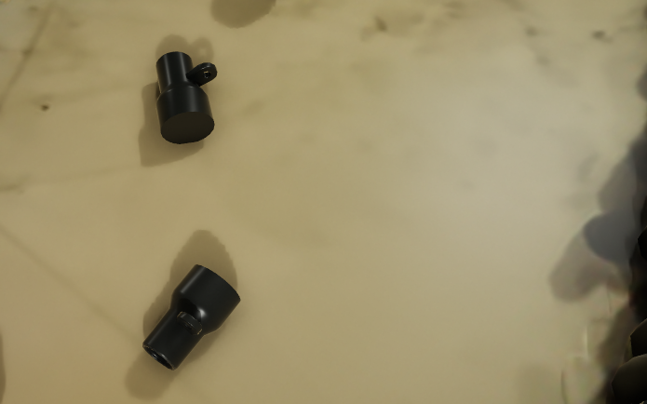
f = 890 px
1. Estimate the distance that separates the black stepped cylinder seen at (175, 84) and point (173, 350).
roughly 5.2 in
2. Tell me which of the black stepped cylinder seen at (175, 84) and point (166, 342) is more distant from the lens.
the black stepped cylinder seen at (175, 84)
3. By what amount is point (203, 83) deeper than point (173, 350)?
roughly 2.7 in
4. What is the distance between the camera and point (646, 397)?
roughly 15.2 in
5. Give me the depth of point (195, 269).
roughly 15.3 in
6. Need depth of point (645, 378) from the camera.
roughly 15.1 in
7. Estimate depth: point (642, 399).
roughly 15.3 in
